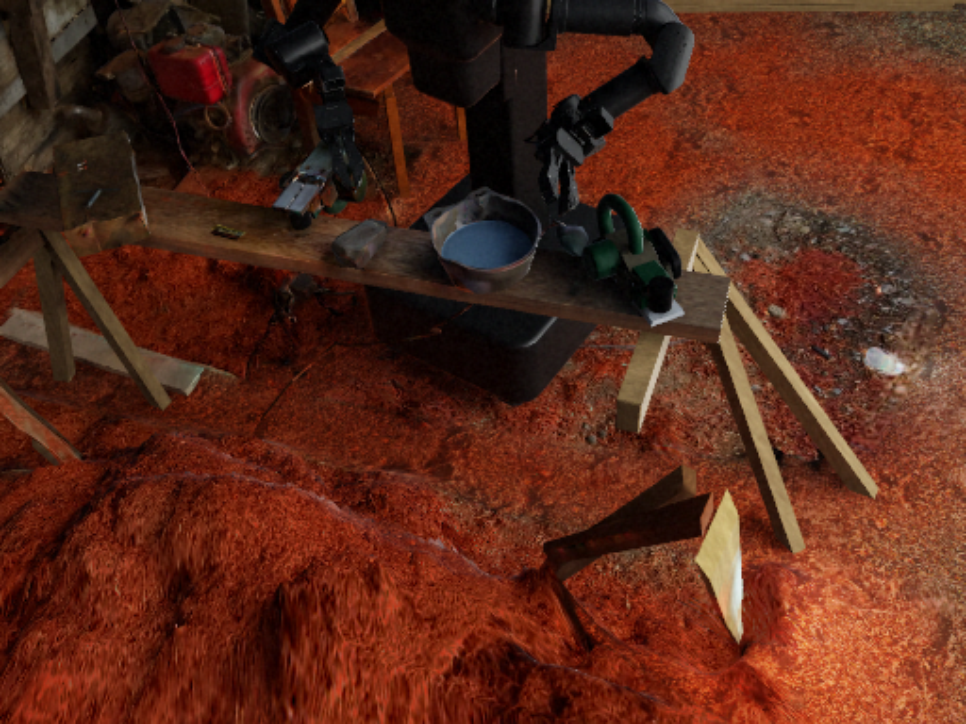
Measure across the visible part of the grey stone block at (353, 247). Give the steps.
Actual size ≈ 12.4 cm
Edge pixels: (340, 261), (378, 224)
Size in pixels = sqrt((378 - 340)^2 + (261 - 224)^2) = 53 px
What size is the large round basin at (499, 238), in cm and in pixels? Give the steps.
Actual size ≈ 23.5 cm
Edge pixels: (441, 261), (537, 217)
Size in pixels = sqrt((537 - 441)^2 + (261 - 217)^2) = 106 px
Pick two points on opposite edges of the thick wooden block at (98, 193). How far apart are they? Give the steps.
Actual size ≈ 18.9 cm
Edge pixels: (58, 201), (141, 186)
Size in pixels = sqrt((141 - 58)^2 + (201 - 186)^2) = 84 px
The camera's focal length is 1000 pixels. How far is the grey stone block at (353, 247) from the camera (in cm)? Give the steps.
Depth = focal length * actual size / size in pixels = 1000 * 12.4 / 53 = 234.0 cm
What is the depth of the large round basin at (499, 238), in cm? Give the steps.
Depth = focal length * actual size / size in pixels = 1000 * 23.5 / 106 = 221.7 cm
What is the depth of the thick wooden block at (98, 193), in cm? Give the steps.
Depth = focal length * actual size / size in pixels = 1000 * 18.9 / 84 = 225.0 cm
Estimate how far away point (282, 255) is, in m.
2.266
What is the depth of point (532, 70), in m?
2.487
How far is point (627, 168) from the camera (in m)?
3.617
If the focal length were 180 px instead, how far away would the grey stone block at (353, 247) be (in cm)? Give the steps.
Depth = focal length * actual size / size in pixels = 180 * 12.4 / 53 = 42.1 cm
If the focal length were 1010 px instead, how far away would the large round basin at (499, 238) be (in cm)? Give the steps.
Depth = focal length * actual size / size in pixels = 1010 * 23.5 / 106 = 223.9 cm
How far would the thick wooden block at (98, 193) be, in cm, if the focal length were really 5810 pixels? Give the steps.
Depth = focal length * actual size / size in pixels = 5810 * 18.9 / 84 = 1307.2 cm
